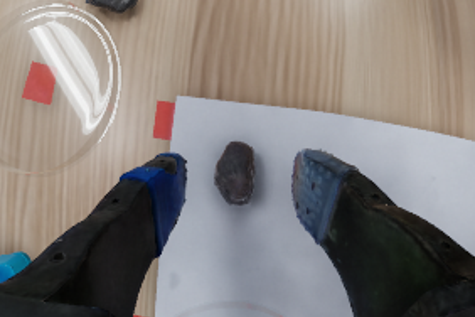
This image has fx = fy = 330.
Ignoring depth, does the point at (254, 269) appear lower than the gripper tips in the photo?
yes
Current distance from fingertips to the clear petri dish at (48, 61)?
0.117 m
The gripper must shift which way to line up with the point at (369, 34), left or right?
right
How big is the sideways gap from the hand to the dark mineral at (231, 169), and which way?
left by 0.001 m
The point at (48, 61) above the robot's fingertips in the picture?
yes
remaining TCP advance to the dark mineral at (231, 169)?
0.010 m
